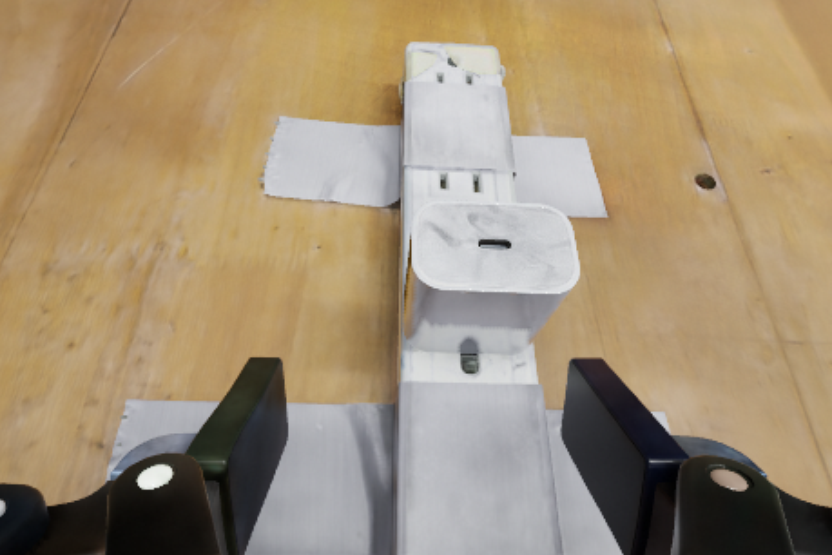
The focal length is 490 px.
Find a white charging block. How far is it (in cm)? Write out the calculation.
Location: (521, 260)
Edge pixels: (406, 274), (576, 281)
Size in pixels = √((576 - 406)² + (281 - 274)²) = 170 px
Actual size ≈ 4.1 cm
Depth = focal length × actual size / size in pixels = 490 × 4.1 / 170 = 11.8 cm
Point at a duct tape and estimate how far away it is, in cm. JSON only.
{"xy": [474, 127], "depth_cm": 20.0}
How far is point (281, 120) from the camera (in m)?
0.236
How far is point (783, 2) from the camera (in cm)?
30.4
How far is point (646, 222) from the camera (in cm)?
21.8
